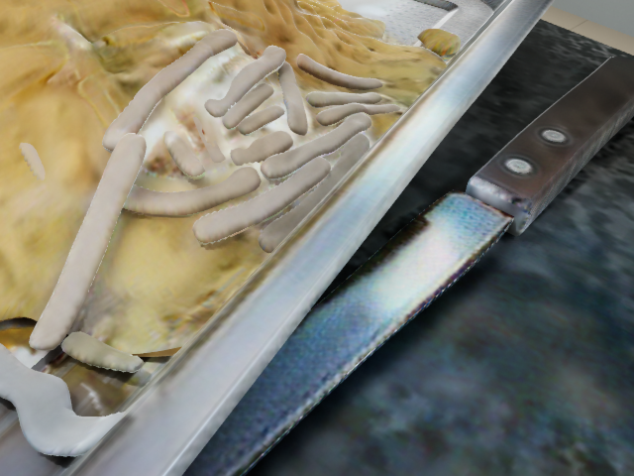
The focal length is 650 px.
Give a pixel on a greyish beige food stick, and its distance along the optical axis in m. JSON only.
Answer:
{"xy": [299, 123], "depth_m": 0.163}

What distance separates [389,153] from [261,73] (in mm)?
40

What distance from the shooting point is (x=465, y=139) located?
207mm

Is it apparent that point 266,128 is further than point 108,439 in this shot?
Yes

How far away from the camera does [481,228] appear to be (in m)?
0.16

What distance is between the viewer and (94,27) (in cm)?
15.1

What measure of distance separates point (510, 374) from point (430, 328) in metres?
0.02

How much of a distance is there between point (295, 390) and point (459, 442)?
33mm

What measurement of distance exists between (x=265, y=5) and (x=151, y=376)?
0.393ft

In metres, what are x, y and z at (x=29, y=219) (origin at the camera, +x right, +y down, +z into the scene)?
(-0.060, -0.004, 0.134)

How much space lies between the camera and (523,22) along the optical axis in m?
0.22

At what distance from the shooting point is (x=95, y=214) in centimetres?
13.1

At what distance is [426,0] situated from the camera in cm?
28.5

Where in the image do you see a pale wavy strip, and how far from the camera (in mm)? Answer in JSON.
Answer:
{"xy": [36, 402], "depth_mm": 114}

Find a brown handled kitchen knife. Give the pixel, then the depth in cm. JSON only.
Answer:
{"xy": [564, 137], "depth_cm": 18.8}

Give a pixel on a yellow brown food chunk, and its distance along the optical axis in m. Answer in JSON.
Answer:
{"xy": [438, 43], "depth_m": 0.239}

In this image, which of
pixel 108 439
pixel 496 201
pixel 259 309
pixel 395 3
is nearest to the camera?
pixel 108 439

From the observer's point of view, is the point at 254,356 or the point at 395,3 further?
the point at 395,3

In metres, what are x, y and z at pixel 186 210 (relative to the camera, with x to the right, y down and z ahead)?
(-0.028, -0.006, 0.140)

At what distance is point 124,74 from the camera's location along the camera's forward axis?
14.6 cm

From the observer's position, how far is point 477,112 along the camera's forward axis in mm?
220
